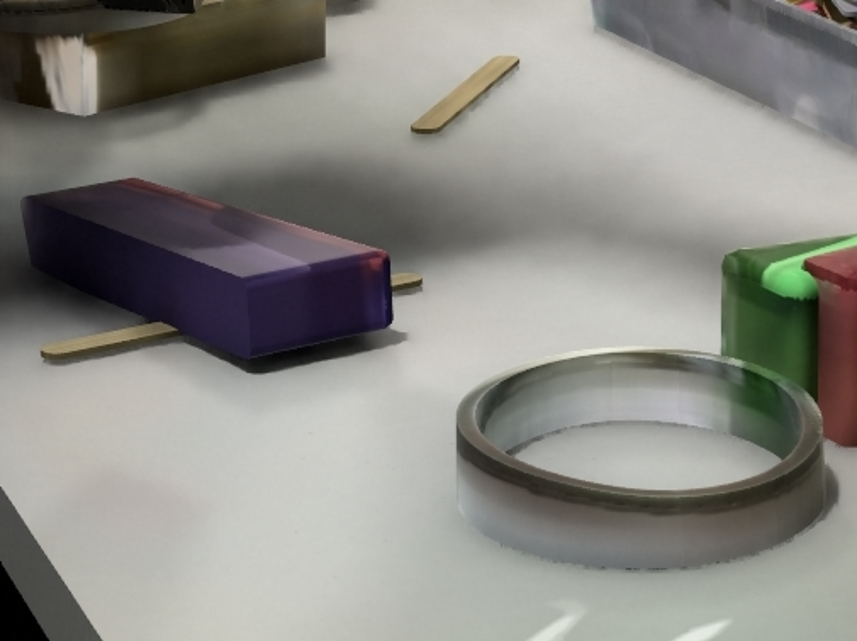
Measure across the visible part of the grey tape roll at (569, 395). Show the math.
Real size ≈ 7.7 cm
Edge pixels: (456, 458), (824, 458)
Apparent size = 824 - 456 = 368 px
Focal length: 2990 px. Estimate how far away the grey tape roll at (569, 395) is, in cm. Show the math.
Depth = focal length × real size / apparent size = 2990 × 7.7 / 368 = 62.6 cm
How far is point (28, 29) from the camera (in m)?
0.962
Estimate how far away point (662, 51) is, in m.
1.051
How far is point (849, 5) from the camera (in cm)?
91.9
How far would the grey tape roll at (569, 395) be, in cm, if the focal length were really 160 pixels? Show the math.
Depth = focal length × real size / apparent size = 160 × 7.7 / 368 = 3.3 cm
